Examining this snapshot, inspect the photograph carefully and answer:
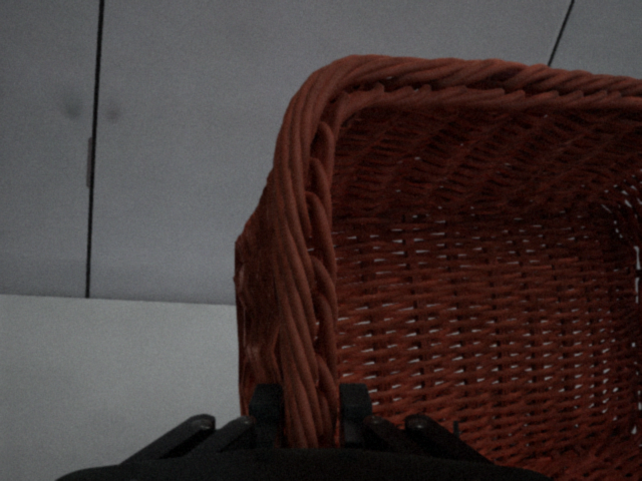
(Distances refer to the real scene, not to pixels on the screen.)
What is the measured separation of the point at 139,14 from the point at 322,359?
0.438 metres

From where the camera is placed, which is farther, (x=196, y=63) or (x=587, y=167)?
(x=196, y=63)

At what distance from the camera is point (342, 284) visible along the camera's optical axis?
261 mm

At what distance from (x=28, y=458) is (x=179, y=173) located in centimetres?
26.4

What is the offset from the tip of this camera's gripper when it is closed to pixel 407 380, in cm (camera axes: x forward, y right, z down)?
(9.5, 3.9, 1.0)

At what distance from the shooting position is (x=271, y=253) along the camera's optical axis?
17.1 centimetres

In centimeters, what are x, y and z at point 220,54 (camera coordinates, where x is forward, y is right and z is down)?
(55.2, -8.5, -15.6)

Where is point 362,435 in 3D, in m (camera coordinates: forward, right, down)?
(0.153, 0.010, 0.045)

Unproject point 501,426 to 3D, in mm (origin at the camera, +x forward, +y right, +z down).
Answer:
(309, 85, 88)

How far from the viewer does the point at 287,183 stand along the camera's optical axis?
158mm

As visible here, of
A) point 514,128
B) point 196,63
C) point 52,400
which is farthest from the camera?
point 196,63

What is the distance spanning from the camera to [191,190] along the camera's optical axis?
23.66 inches

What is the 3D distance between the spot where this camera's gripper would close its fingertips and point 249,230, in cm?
6.6

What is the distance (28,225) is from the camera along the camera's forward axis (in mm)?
577

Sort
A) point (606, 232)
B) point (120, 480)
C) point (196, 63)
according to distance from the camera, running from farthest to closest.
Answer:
point (196, 63)
point (606, 232)
point (120, 480)

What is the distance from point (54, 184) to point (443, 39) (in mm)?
368

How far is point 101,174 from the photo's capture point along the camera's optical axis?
22.57 inches

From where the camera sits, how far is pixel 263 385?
178mm

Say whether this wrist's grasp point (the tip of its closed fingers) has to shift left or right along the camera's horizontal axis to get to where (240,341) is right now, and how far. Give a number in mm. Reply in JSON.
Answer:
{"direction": "left", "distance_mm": 28}

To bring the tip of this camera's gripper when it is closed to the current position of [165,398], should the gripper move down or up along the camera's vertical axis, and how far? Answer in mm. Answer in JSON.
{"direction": "down", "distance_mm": 77}

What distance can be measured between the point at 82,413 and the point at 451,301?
324 millimetres

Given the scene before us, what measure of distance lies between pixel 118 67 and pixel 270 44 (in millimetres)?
127

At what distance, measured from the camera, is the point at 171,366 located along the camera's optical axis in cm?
55.9

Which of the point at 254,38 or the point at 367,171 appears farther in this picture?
the point at 254,38

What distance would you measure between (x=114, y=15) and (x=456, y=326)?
383mm

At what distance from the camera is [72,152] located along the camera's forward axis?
558 millimetres

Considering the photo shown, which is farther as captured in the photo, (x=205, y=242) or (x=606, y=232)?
(x=205, y=242)
